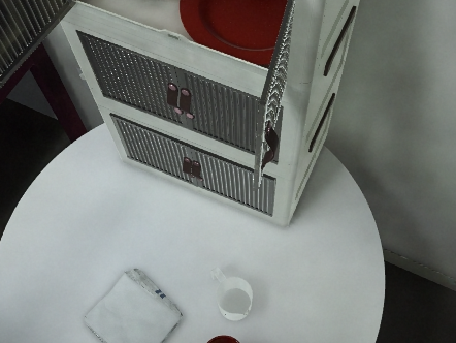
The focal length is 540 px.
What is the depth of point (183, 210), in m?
1.332
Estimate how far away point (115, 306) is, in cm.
119.5
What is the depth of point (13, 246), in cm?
127.1
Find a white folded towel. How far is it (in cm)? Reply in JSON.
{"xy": [139, 307], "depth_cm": 119.4}
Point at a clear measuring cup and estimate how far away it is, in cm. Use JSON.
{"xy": [238, 294], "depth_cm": 123.3}
